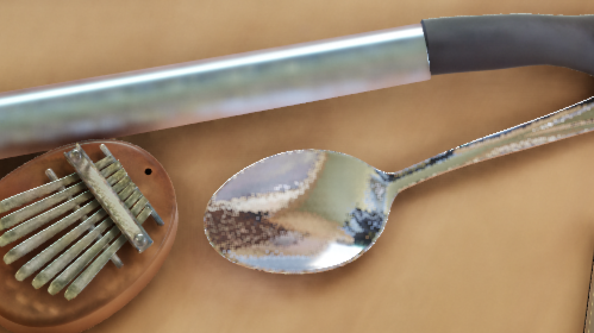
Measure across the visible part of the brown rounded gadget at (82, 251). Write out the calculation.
Actual span: about 5.4 cm
Edge pixels: (24, 164), (120, 307)
Span in pixels = sqrt((120 - 24)^2 + (307 - 164)^2) = 172 px
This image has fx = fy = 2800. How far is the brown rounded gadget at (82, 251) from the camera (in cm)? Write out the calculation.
Depth = focal length * actual span / span in pixels = 2800 * 5.4 / 172 = 87.9 cm
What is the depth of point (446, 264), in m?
0.889
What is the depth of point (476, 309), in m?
0.885
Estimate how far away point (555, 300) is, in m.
0.887
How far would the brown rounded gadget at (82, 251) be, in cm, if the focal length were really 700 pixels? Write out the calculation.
Depth = focal length * actual span / span in pixels = 700 * 5.4 / 172 = 22.0 cm
